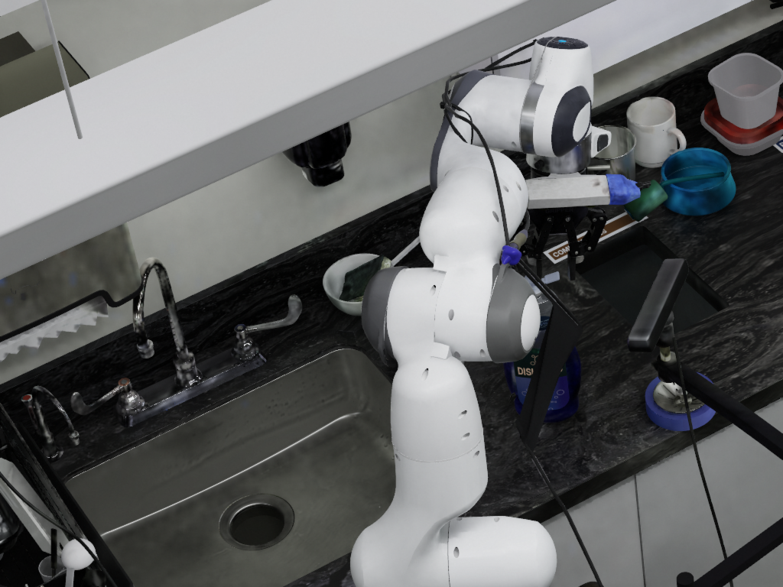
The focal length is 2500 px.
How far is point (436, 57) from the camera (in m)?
2.05
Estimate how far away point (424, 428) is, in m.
2.96
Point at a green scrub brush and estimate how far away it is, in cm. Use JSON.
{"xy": [635, 209], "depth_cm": 400.0}
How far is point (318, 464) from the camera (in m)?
3.93
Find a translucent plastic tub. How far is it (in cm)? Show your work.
Pixel: (752, 98)
Endpoints: (737, 54), (763, 123)
Apparent size = sqrt((763 - 737)^2 + (123 - 54)^2) = 74 px
Physical size ≈ 12.4 cm
Distance from the camera = focal length * physical size / apparent size = 2500 * 12.4 / 74 = 418.9 cm
